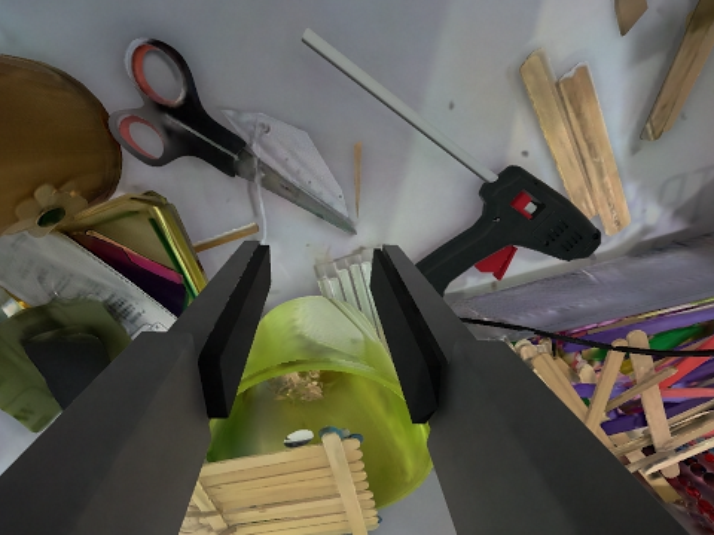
Of the spot at (58, 205) and the spot at (26, 240), which lies nearer to the camera? Use a full sentence.
For the spot at (58, 205) versus the spot at (26, 240), closer to the camera is the spot at (58, 205).
please estimate depth for the spot at (91, 104)
Answer in mm. Use a full sentence.
In this image, the depth of the spot at (91, 104) is roughly 155 mm.
How far does the spot at (137, 232) lie from the point of view of this shot in mm? Use a full sentence.
From the lens, the spot at (137, 232) is about 183 mm away.
Seen from the camera, which is farther off, the spot at (84, 192) or the spot at (296, 483)? Use a full sentence.
Of the spot at (84, 192) and the spot at (296, 483), the one farther from the camera is the spot at (296, 483).
